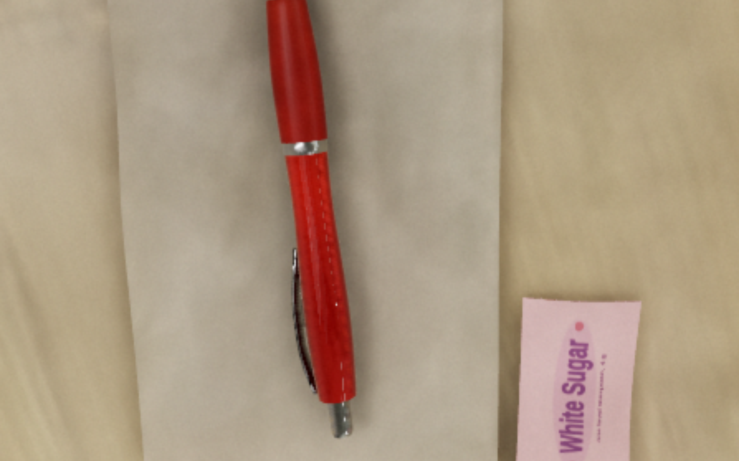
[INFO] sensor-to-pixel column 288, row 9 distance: 21.1 centimetres
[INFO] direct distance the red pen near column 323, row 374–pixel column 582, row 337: 7.5 centimetres
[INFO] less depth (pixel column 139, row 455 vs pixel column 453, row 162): pixel column 453, row 162
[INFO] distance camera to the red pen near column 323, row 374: 23.1 centimetres
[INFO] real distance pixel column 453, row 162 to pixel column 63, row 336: 12.7 centimetres
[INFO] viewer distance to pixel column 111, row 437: 26.3 centimetres
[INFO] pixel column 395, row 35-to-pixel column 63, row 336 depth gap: 3.8 centimetres
